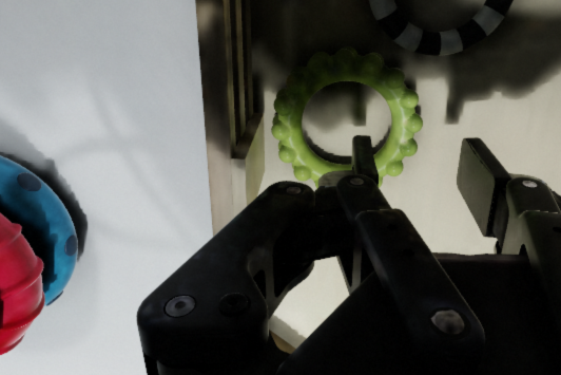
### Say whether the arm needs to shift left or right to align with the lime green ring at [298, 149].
left

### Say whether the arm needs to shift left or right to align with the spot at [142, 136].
left

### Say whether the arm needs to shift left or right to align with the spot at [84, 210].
left

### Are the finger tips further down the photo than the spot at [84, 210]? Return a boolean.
false

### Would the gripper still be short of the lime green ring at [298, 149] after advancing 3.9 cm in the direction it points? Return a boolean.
false

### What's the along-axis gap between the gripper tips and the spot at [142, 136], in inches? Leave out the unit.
1.4

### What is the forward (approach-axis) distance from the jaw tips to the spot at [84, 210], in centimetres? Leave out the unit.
3.4

